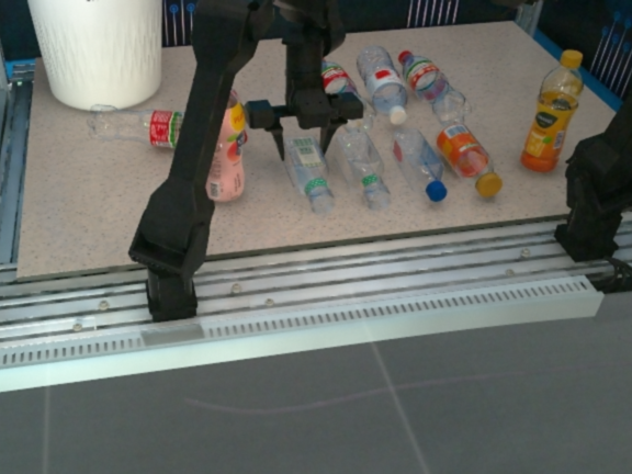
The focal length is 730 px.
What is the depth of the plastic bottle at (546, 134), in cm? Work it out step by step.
Physical size ≈ 18.5 cm
Edge pixels: (535, 172), (568, 65)
Size in pixels = √((568 - 535)² + (172 - 65)²) = 112 px
Distance from the camera = focal length · physical size / size in pixels = 730 · 18.5 / 112 = 120.6 cm
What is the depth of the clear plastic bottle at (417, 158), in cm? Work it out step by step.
Physical size ≈ 6.3 cm
Edge pixels: (399, 169), (432, 149)
Size in pixels = √((432 - 399)² + (169 - 149)²) = 39 px
Distance from the camera = focal length · physical size / size in pixels = 730 · 6.3 / 39 = 117.9 cm
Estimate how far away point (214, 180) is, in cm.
113.5
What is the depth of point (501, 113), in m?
1.375
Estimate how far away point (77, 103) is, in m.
1.377
